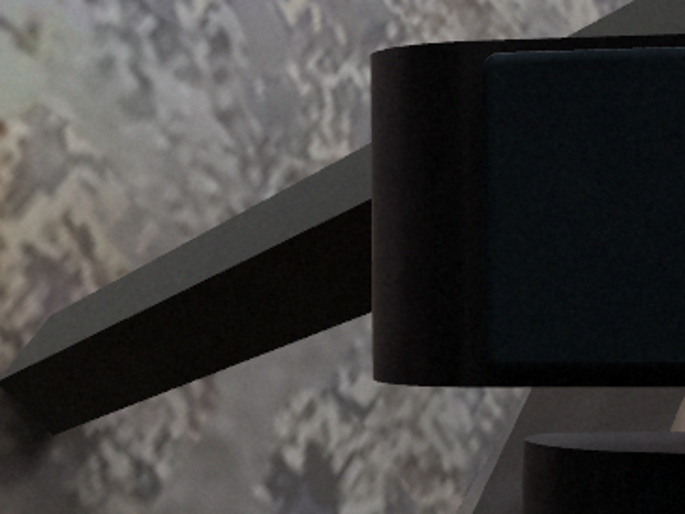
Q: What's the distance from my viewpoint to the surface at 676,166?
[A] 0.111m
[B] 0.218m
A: A
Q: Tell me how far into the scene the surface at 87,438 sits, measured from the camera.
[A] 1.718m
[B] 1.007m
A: B
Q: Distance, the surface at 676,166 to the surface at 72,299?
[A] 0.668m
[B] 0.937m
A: B
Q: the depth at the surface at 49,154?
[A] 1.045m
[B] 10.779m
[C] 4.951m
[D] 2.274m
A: A
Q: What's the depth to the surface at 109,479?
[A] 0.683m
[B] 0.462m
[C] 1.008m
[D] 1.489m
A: C
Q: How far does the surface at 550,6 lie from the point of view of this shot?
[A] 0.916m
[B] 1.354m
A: B
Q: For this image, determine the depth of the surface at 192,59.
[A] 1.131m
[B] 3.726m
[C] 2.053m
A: A
